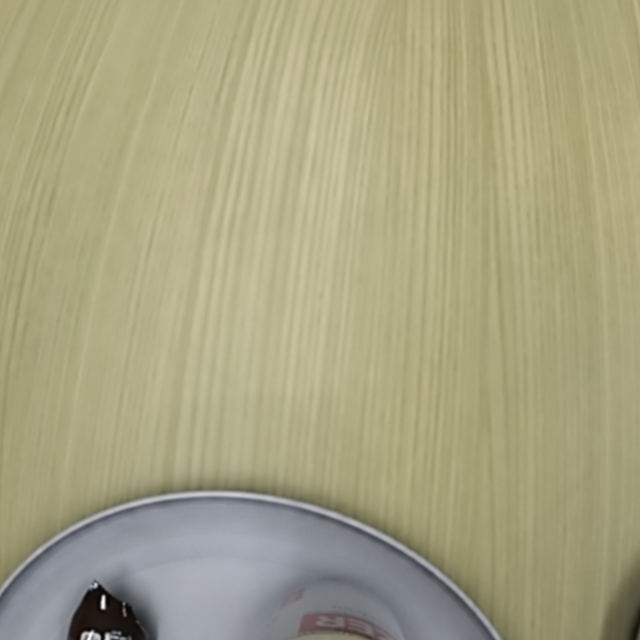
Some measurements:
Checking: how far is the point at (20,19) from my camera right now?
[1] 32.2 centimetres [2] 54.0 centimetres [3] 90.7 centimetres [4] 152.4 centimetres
1

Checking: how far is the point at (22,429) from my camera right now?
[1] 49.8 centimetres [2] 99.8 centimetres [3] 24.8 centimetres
3

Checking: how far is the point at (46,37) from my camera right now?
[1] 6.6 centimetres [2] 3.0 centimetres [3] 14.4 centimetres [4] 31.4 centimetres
4

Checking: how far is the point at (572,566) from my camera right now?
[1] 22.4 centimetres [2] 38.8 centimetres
1

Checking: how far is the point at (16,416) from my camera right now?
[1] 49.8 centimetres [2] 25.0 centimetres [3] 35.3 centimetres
2

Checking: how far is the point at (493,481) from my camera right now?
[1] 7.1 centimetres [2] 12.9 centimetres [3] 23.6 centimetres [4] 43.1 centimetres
3

